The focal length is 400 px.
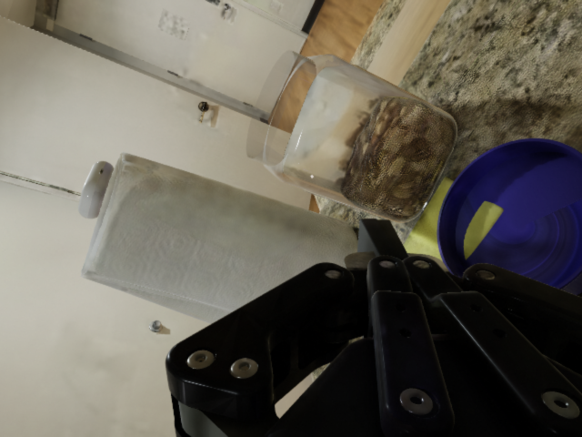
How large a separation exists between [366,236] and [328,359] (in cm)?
5.2

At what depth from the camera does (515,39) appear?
347 millimetres

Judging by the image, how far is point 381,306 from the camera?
9.5 centimetres

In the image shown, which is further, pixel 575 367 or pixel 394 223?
pixel 394 223

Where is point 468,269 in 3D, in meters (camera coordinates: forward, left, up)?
(0.119, -0.054, -0.016)

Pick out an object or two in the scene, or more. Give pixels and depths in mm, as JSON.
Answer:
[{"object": "clear container", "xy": [302, 100], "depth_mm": 326}]

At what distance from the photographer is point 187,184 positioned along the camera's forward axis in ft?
1.279

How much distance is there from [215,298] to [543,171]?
302 mm

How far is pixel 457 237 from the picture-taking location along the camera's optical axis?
0.321 meters

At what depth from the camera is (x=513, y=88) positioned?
333 mm

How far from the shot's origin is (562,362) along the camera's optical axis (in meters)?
0.110

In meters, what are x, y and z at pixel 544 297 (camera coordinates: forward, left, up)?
(0.106, -0.068, -0.021)

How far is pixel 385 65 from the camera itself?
28.87 inches

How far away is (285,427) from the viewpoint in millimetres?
72

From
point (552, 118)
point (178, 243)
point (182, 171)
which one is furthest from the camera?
point (182, 171)

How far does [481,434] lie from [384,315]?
0.029 m

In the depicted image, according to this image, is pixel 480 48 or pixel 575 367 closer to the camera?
pixel 575 367

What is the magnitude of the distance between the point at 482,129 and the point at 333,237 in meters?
0.188
